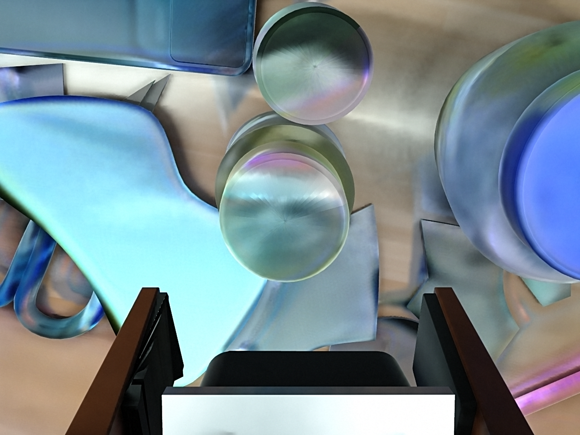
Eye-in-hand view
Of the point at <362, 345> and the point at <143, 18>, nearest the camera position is the point at <143, 18>.
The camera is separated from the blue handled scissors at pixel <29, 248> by 27.4 centimeters.
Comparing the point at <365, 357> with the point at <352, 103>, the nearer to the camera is the point at <365, 357>.
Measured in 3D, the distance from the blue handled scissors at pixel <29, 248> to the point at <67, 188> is 4.0 centimeters.
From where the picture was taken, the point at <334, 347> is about 30.0 centimeters away.
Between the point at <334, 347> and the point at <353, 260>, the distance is 5.1 centimeters.
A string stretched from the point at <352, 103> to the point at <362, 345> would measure 15.7 centimeters.
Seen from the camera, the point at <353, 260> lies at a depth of 28.5 centimeters.
